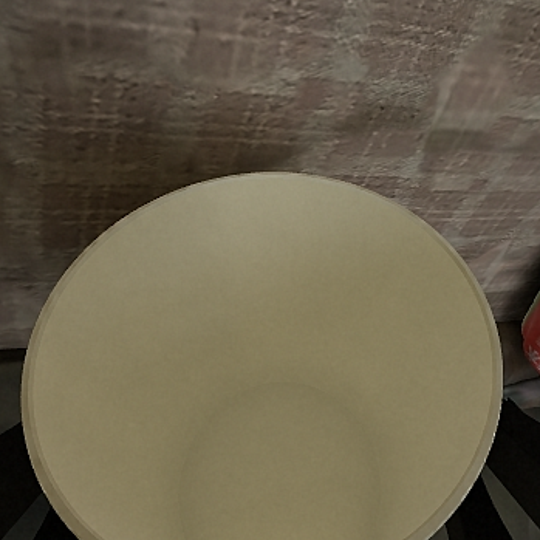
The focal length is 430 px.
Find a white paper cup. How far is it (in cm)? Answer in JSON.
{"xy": [259, 384], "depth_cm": 16.0}
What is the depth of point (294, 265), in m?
0.118
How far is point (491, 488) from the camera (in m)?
0.255
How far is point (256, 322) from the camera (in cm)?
13.6
